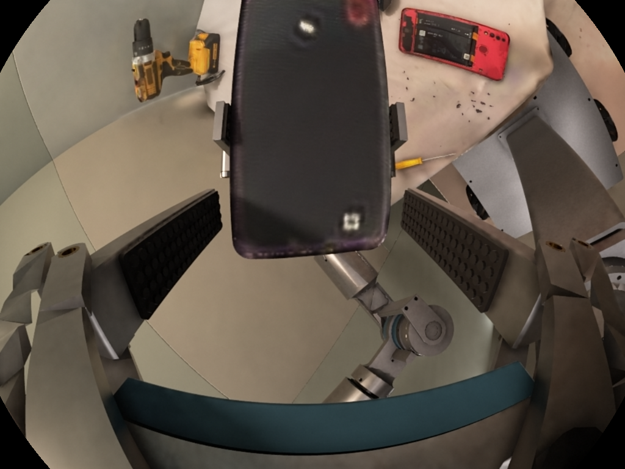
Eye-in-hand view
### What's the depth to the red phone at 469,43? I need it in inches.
8.5

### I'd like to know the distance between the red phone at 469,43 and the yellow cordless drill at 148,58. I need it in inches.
23.5

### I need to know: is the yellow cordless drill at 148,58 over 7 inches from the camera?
yes

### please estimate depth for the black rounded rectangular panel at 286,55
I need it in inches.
4.1

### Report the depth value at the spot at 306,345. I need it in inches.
20.5

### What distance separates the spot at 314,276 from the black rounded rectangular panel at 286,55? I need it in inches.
21.2

